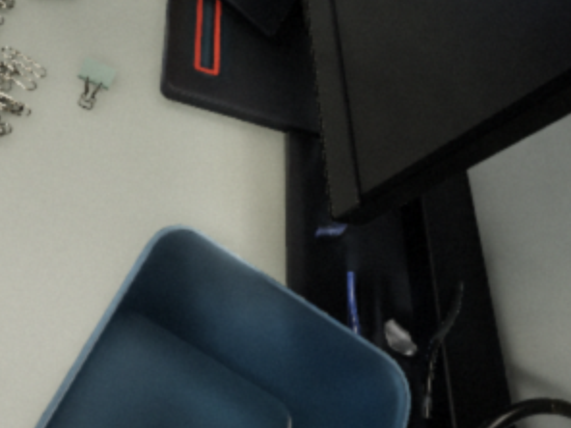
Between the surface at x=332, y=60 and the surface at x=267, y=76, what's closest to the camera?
surface at x=332, y=60
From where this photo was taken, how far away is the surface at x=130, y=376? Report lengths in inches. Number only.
11.6
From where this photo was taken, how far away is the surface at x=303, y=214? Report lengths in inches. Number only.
15.4
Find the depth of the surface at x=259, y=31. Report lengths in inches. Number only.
16.8
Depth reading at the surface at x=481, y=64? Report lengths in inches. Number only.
7.4
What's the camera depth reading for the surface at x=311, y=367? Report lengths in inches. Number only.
11.4
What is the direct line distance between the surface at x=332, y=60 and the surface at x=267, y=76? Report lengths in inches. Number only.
6.4
